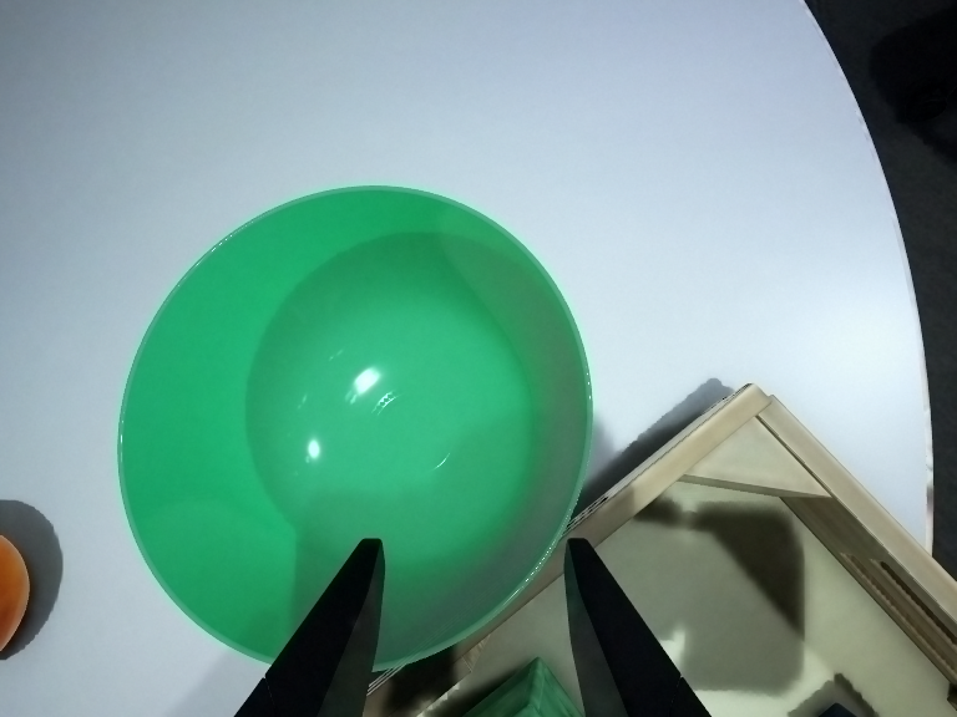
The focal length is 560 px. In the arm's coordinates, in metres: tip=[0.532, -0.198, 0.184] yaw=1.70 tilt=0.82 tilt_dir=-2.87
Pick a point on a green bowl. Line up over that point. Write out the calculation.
Green bowl: at (419, 393)
Where the gripper would land: (511, 528)
Error right in the image ≈ -0.044 m
Error up in the image ≈ 0.057 m
Image right, in the arm's axes = (cos(yaw), sin(yaw)) = (cos(1.70), sin(1.70)) = (-0.129, 0.992)
Image up, in the arm's axes = (-sin(yaw), cos(yaw)) = (-0.992, -0.129)
Move = error right × image right + error up × image up = -0.044 × (-0.129, 0.992) + 0.057 × (-0.992, -0.129) = (-0.051, -0.051) m
New position = tip + move = (0.532, -0.198) + (-0.051, -0.051) = (0.481, -0.249) m
Length of the move = √((-0.051)² + (-0.051)²) = 0.072 m
Already lined up (within 0.02 m)? 0.072 ≥ 0.02, so no
